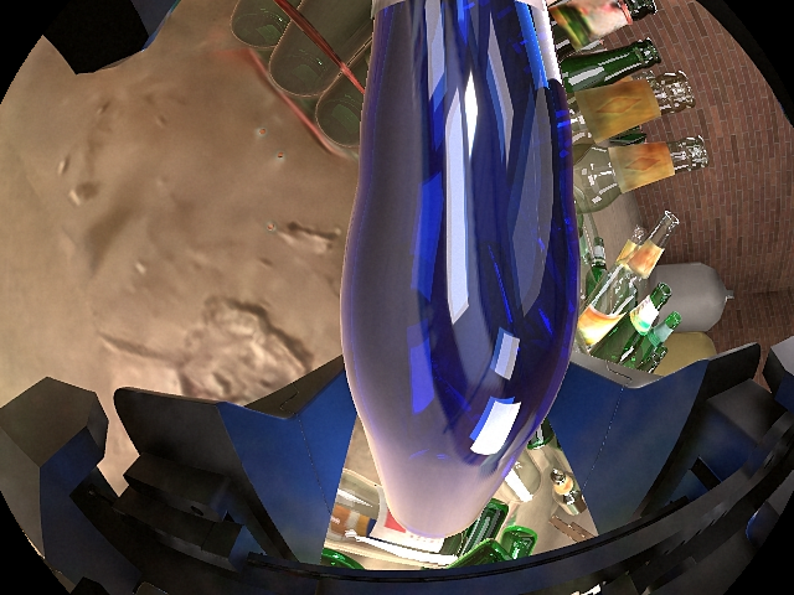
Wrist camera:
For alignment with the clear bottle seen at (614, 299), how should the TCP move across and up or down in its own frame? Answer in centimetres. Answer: Right: 28.3 centimetres / down: 4.8 centimetres
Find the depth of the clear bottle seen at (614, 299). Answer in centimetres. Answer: 35.1 centimetres
